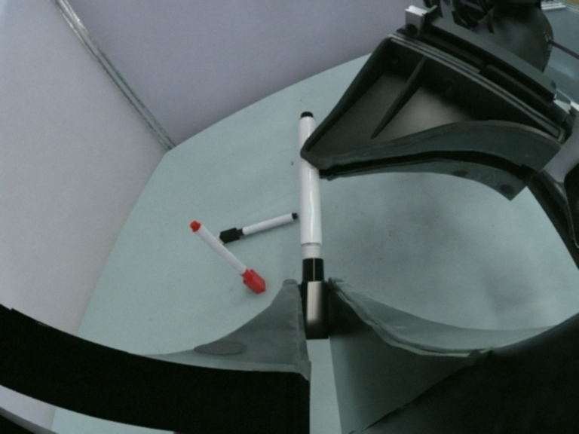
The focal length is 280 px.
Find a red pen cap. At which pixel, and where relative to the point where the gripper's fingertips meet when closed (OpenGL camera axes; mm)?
(257, 284), offset (-40, -43, -155)

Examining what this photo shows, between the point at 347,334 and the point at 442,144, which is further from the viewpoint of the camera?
the point at 442,144

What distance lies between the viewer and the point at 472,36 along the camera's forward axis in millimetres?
94

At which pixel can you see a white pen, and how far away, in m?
[279, 221], 0.324 m

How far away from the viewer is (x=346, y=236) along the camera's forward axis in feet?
0.896

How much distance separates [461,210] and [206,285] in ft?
0.938

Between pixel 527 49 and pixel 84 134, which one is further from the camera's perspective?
pixel 84 134

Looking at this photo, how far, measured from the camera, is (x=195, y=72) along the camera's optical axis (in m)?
0.693

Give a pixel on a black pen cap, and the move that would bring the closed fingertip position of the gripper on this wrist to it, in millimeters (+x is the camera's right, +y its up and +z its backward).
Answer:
(236,235), offset (-75, -1, -233)

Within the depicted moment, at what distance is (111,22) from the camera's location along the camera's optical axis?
1.823 feet

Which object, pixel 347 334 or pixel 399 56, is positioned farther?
pixel 399 56

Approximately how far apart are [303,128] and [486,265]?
6.89 inches

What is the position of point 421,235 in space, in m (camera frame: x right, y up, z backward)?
(0.116, -0.016, -0.232)

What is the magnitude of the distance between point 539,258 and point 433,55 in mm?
176

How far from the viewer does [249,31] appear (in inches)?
24.19

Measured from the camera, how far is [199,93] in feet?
2.425

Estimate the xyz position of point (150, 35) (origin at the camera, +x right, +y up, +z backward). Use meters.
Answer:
(-0.381, 0.499, -0.601)

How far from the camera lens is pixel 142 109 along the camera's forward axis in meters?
0.735

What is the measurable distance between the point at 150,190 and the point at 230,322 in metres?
0.511

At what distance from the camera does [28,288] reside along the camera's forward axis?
1.152 feet
